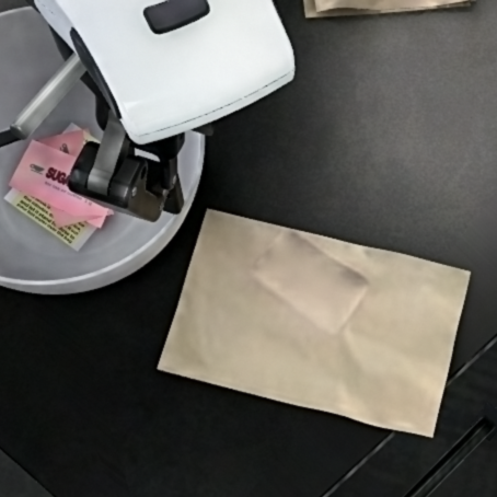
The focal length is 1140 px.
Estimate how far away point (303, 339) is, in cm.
67.2
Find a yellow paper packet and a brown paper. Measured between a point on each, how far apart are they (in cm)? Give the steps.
Yellow paper packet: pixel (67, 234), depth ~ 67.3 cm
Brown paper: pixel (238, 327), depth ~ 67.1 cm
Gap in the image plane ~ 11.5 cm
Depth gap = 67.3 - 67.1 = 0.2 cm
Total distance = sqrt(gap in the image plane**2 + depth gap**2) = sqrt(11.5**2 + 0.2**2) = 11.5 cm
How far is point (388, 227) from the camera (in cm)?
69.6
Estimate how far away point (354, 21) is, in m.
0.733
